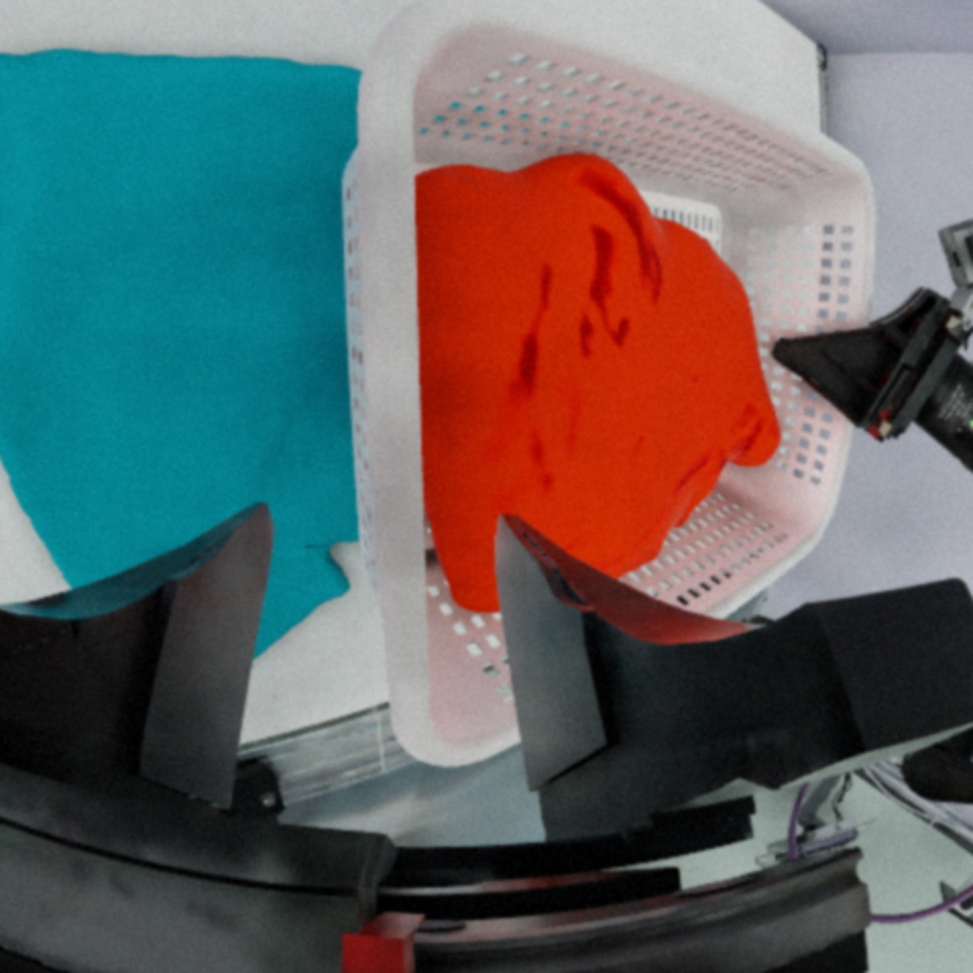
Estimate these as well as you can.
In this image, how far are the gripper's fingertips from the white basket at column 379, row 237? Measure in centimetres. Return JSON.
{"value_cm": 6.4}

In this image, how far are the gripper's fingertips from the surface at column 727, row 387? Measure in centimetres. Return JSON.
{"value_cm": 26.1}

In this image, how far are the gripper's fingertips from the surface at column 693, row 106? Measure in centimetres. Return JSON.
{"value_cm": 19.0}

